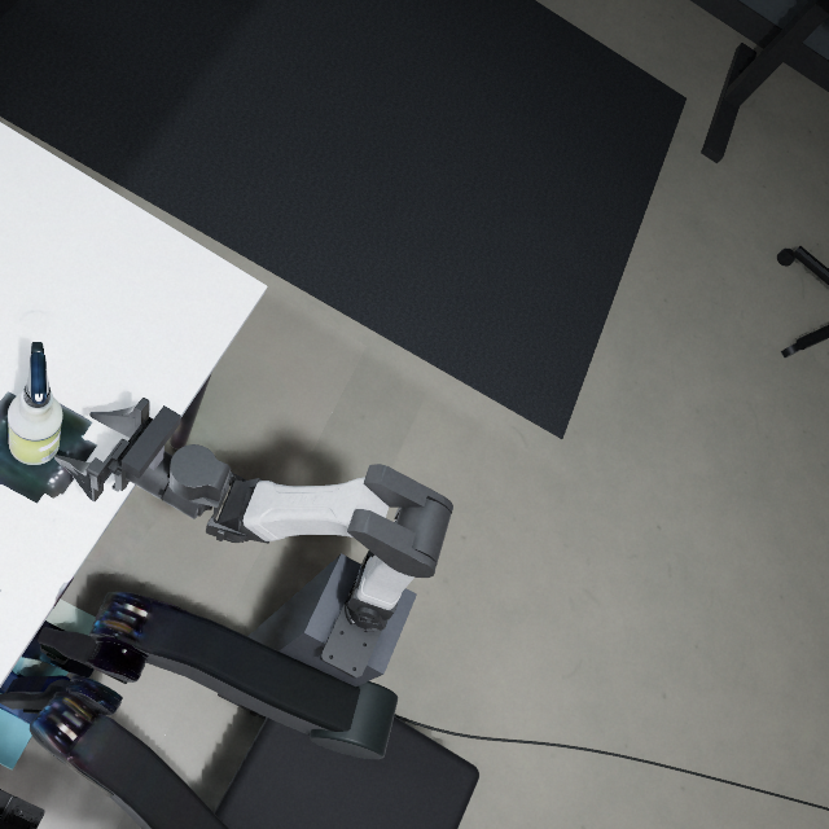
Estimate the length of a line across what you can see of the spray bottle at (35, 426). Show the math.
Physical size ≈ 6.6 cm
Opposite edges: (9, 426), (60, 426)
Size in the image = 60 - 9 = 51 px
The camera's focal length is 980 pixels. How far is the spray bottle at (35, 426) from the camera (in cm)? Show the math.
Depth = focal length × physical size / size in the image = 980 × 6.6 / 51 = 126.8 cm
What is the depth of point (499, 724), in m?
2.330
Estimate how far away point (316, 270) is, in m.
2.626
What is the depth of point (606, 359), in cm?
287.1
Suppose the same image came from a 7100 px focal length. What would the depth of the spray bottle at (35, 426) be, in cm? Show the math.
Depth = focal length × physical size / size in the image = 7100 × 6.6 / 51 = 918.8 cm
